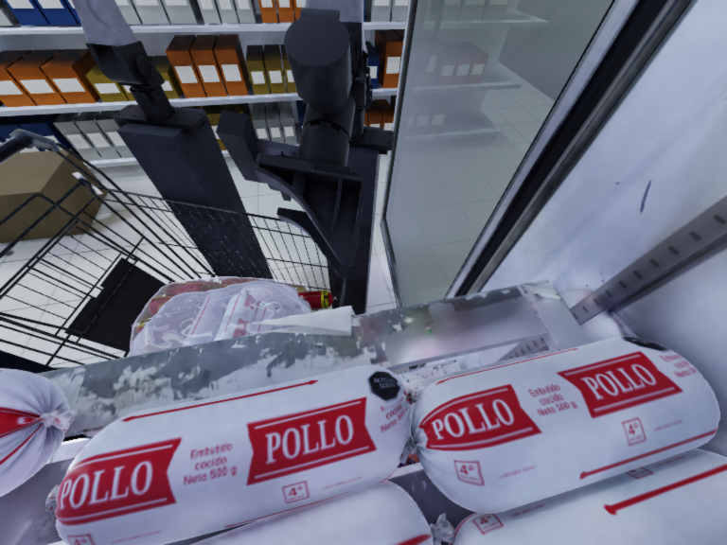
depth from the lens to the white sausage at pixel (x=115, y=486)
12.1 centimeters

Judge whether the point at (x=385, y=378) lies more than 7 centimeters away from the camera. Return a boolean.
true

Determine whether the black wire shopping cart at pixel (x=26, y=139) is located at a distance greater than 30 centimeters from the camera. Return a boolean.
true

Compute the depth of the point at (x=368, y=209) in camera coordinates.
70.6 centimeters

